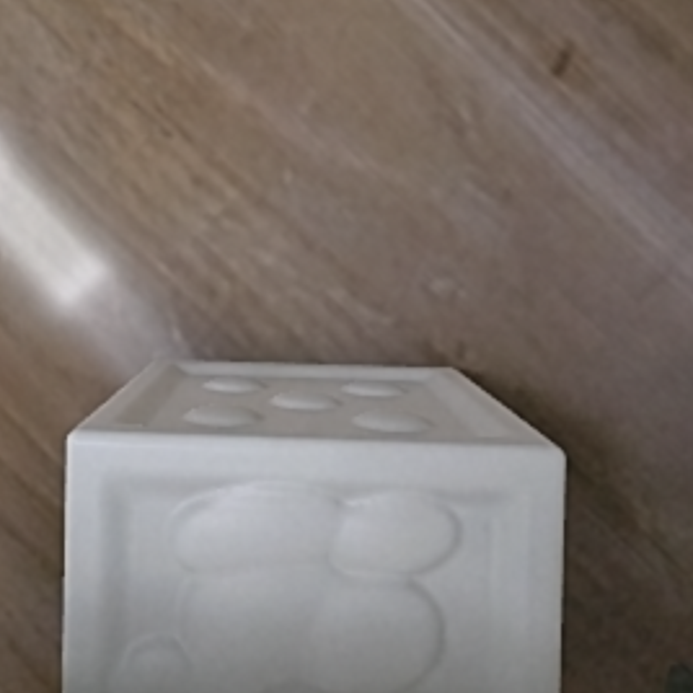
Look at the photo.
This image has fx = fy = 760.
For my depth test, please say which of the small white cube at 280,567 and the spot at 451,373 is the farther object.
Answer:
the spot at 451,373
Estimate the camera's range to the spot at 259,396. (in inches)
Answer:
4.4 in
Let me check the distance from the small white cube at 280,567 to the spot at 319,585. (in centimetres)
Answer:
0.5 cm
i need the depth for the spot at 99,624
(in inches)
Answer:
3.3 in
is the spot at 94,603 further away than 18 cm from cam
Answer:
no
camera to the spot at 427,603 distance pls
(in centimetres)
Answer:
8.7 cm
